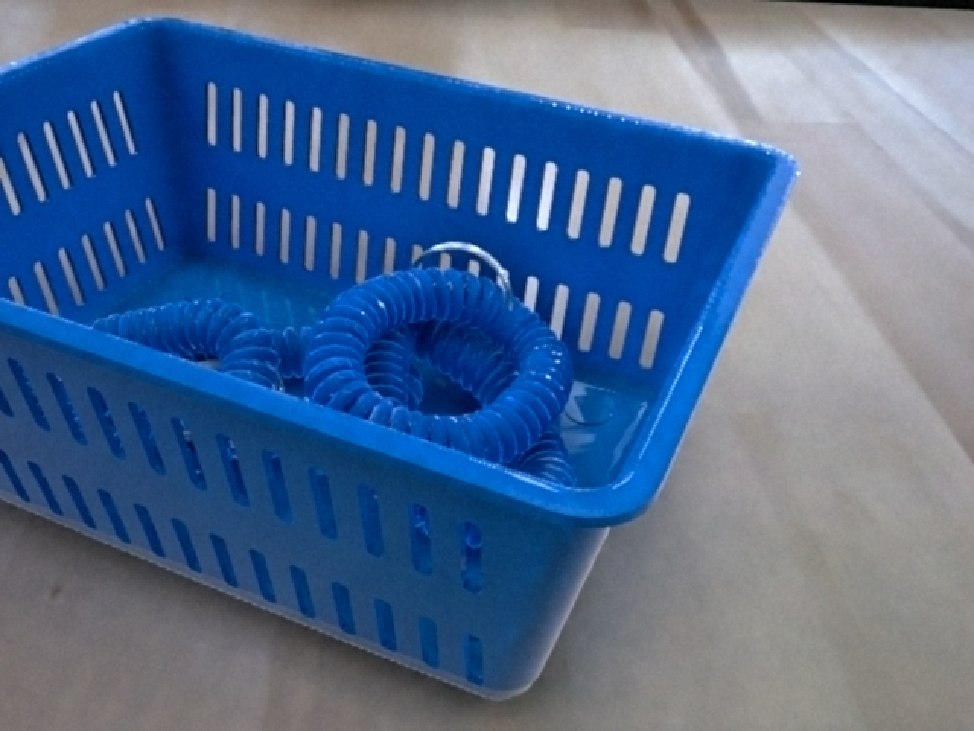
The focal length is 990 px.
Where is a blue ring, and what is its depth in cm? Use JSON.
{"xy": [478, 430], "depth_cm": 16.9}
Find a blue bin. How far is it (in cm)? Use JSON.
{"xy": [537, 535], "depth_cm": 11.4}
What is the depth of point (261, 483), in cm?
13.3
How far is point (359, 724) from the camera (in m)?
0.150
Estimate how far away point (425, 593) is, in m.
0.134
